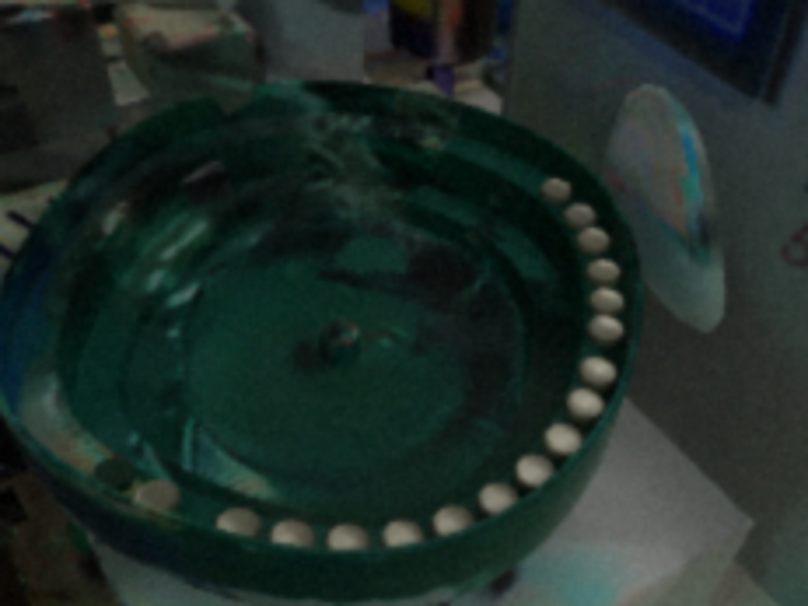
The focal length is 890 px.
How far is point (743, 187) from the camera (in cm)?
44.2
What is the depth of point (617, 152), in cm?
43.2
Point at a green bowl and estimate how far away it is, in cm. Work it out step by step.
Position in the image: (211, 338)
Endpoints: (21, 241), (608, 437)
Span in the image = √((608 − 21)² + (437 − 241)²) = 619 px
Real span ≈ 27.3 cm
Depth = focal length × real span ÷ span in the image = 890 × 27.3 ÷ 619 = 39.3 cm
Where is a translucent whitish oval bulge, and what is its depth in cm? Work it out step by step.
Position in the image: (666, 180)
Endpoints: (626, 101), (720, 321)
Span in the image = √((720 − 626)² + (321 − 101)²) = 239 px
Real span ≈ 11.6 cm
Depth = focal length × real span ÷ span in the image = 890 × 11.6 ÷ 239 = 43.2 cm
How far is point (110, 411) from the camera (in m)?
0.380
